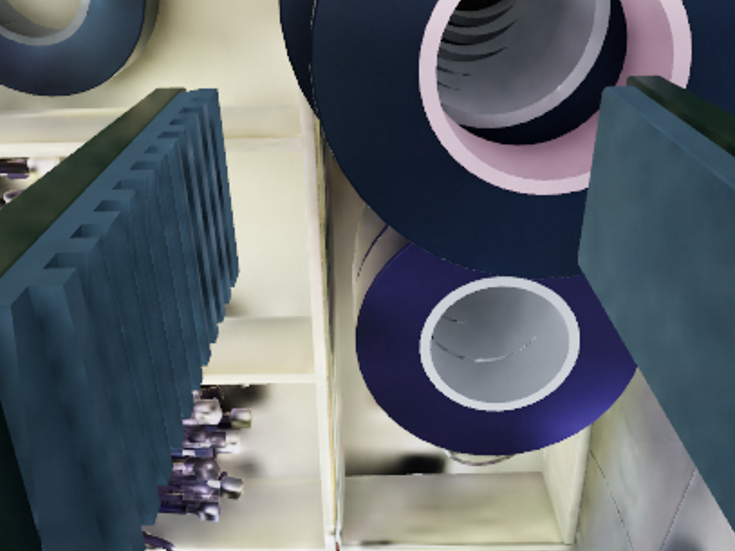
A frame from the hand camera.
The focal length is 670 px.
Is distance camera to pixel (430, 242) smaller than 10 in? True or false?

True.

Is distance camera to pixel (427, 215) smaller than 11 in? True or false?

True.

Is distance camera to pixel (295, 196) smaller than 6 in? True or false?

False.

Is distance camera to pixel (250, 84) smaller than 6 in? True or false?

False.

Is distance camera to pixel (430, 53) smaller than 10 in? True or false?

True.

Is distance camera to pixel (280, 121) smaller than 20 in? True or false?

True.

